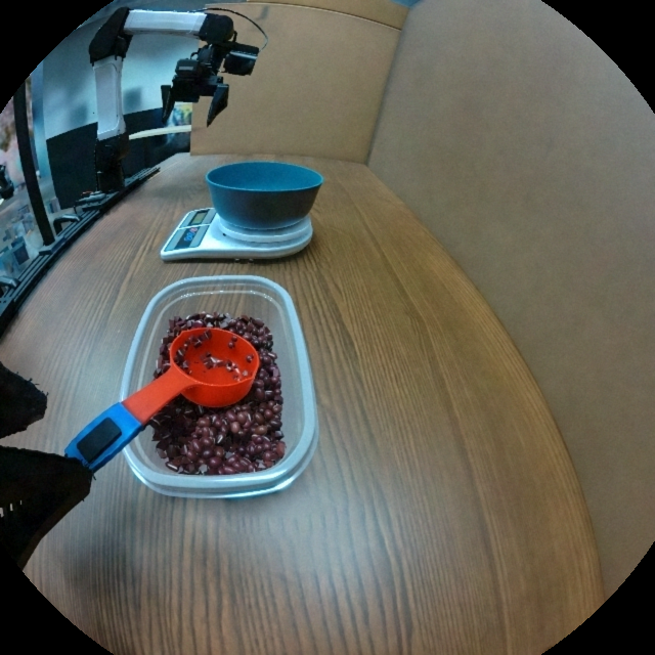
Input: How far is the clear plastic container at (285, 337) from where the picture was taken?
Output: about 0.189 meters
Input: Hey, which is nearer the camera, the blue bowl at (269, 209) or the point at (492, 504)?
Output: the point at (492, 504)
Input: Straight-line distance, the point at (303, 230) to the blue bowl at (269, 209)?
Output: about 0.073 meters
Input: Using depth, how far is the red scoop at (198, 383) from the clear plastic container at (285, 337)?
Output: about 0.069 meters
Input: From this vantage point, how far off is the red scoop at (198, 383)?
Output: about 0.147 meters
